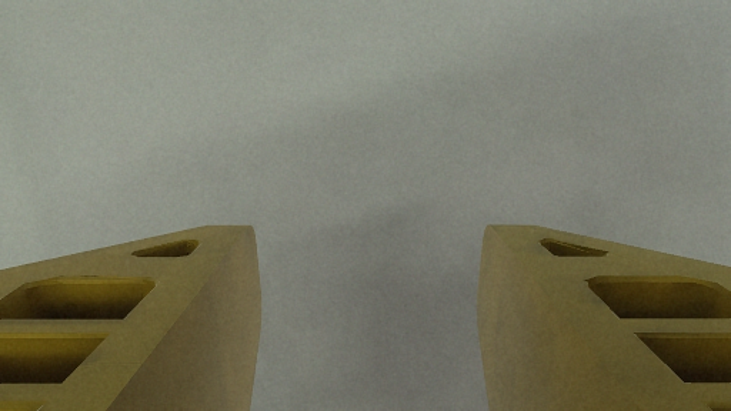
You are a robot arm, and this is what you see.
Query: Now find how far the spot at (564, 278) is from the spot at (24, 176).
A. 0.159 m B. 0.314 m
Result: A
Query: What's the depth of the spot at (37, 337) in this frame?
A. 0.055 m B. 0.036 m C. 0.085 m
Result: A
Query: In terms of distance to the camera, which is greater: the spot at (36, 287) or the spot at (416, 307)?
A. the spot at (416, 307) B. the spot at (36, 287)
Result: A
